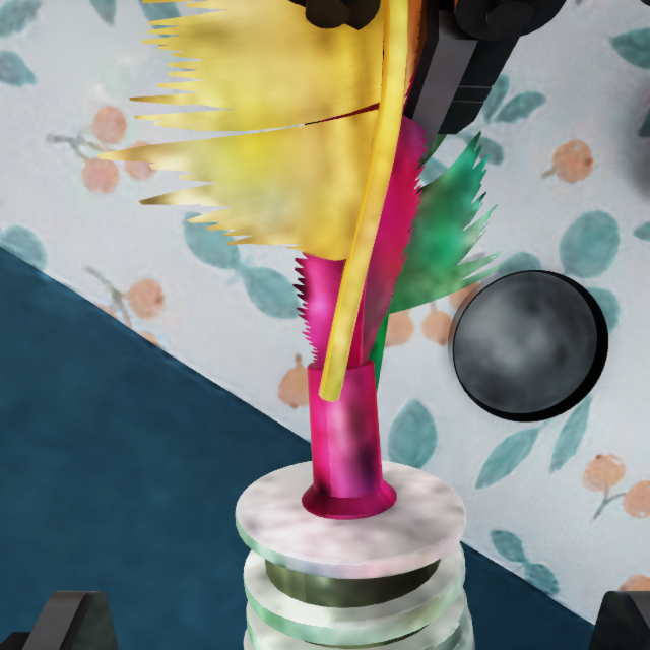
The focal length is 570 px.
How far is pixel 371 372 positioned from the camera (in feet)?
0.307

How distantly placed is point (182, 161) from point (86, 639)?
6.9 cm

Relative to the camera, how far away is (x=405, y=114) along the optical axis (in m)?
0.089

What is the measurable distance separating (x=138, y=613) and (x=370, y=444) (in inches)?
13.05

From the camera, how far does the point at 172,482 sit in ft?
1.117

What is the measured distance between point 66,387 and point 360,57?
31.0 centimetres

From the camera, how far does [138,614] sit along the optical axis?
356mm

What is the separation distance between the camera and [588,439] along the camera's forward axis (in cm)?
33.3

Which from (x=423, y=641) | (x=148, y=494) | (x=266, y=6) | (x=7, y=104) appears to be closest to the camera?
(x=266, y=6)

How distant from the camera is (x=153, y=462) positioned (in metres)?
0.338

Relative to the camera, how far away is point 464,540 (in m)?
0.345

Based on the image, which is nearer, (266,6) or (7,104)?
(266,6)

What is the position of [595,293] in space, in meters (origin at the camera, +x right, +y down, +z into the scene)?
(0.151, -0.018, 0.318)

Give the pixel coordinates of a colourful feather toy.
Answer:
[342, 529]

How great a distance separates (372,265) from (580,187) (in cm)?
26.1

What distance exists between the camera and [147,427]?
1.097ft

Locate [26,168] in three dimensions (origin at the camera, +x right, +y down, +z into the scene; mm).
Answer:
(-160, -84, 307)

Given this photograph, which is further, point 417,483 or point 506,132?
point 506,132
